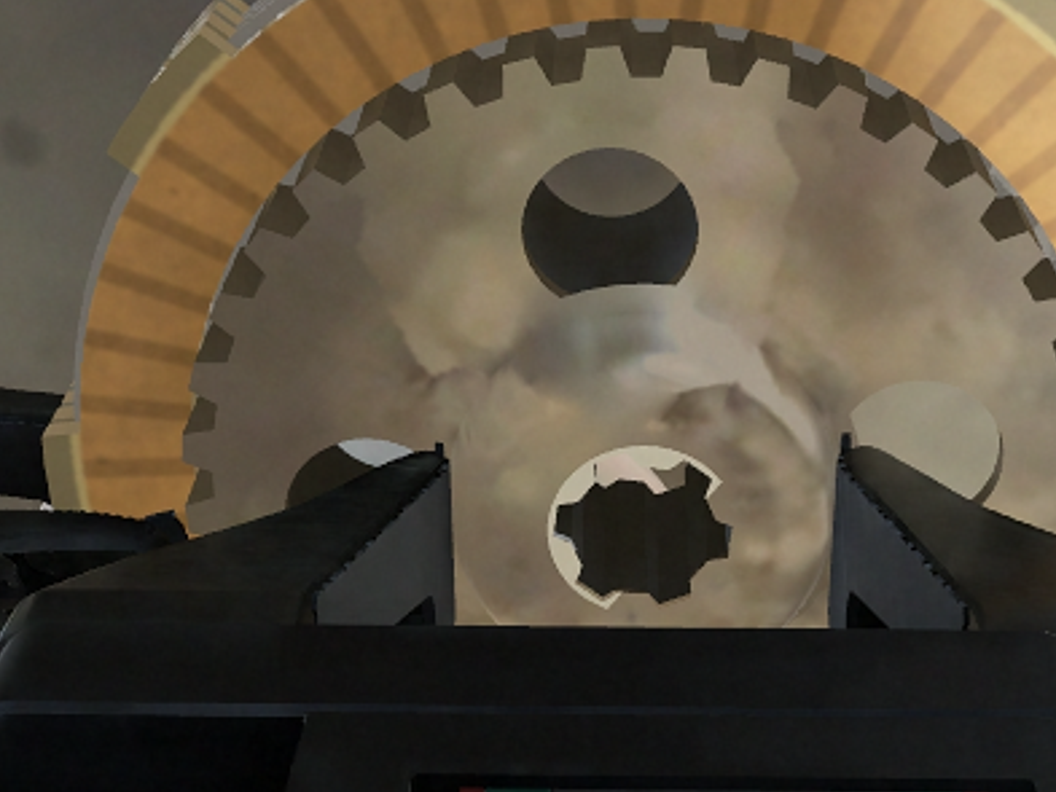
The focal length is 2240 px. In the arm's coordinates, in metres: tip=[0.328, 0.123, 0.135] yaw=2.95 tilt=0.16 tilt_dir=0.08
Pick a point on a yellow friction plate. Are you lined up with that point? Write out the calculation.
Yellow friction plate: at (939, 36)
Spot straight below the gripper: (762, 77)
Offset right in the image ≈ 0.025 m
Offset up in the image ≈ 0.045 m
Image right, in the arm's axes = (cos(yaw), sin(yaw)) = (cos(2.95), sin(2.95)) = (-0.982, 0.190)
Image up, in the arm's axes = (-sin(yaw), cos(yaw)) = (-0.190, -0.982)
Move = offset right · image right + offset up · image up = 0.025 · (-0.982, 0.190) + 0.045 · (-0.190, -0.982) = (-0.033, -0.039) m
New position = tip + move = (0.328, 0.123) + (-0.033, -0.039) = (0.295, 0.084) m
Distance to move = √((-0.033)² + (-0.039)²) = 0.051 m
Lined up (within 0.02 m)? 0.051 ≥ 0.02, so no
